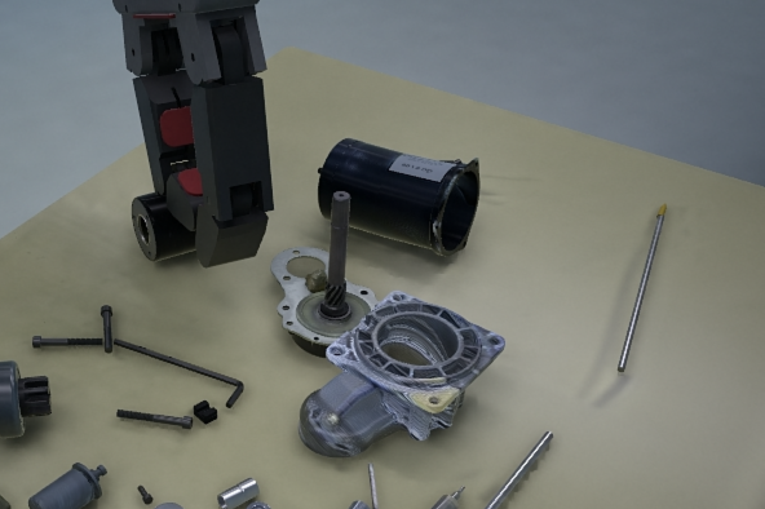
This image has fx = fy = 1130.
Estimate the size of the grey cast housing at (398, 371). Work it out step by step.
Actual size: about 12.7 cm
Endpoints: (339, 458), (443, 307)
Size in the image = sqrt((443 - 339)^2 + (458 - 307)^2) = 183 px
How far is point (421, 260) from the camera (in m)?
0.894
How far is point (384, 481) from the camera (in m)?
0.712
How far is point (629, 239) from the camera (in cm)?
91.9
